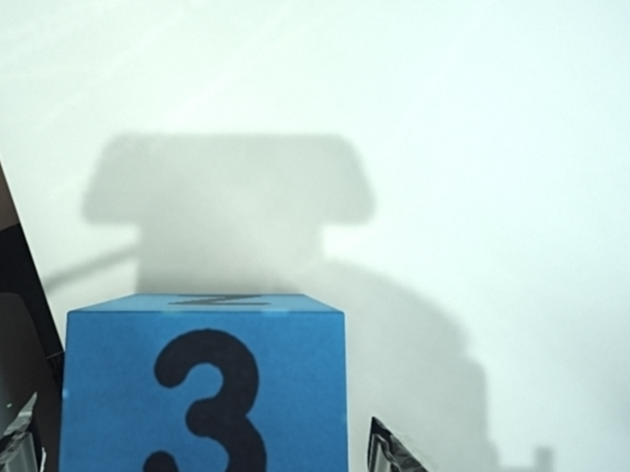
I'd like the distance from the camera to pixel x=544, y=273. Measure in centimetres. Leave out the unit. 14.3
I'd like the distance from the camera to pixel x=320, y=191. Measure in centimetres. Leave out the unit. 13.4
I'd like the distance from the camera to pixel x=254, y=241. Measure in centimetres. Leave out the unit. 13.0
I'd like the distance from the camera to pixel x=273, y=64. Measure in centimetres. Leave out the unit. 13.4
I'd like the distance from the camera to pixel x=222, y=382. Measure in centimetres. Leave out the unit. 7.7
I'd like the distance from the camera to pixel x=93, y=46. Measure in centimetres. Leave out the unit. 12.6
